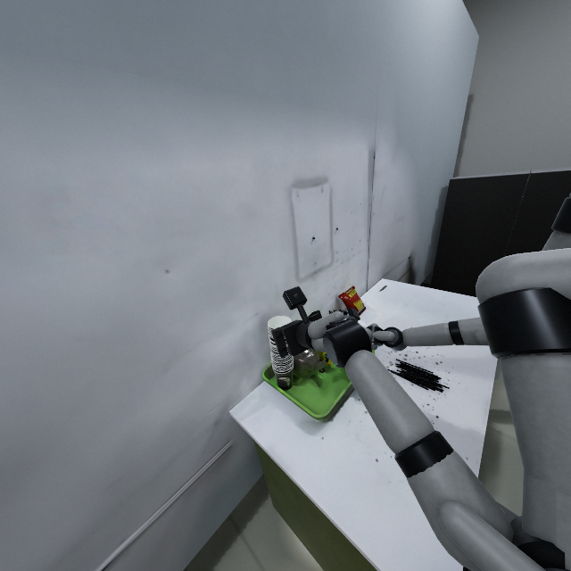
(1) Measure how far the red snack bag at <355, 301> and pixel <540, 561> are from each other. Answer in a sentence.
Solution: I get 952 millimetres.
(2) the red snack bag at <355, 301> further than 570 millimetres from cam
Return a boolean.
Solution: true
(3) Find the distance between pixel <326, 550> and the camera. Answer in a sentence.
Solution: The camera is 732 millimetres from pixel <326, 550>.
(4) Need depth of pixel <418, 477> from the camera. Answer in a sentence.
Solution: Its depth is about 241 millimetres.
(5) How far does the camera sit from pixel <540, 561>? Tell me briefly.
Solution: Approximately 179 millimetres.
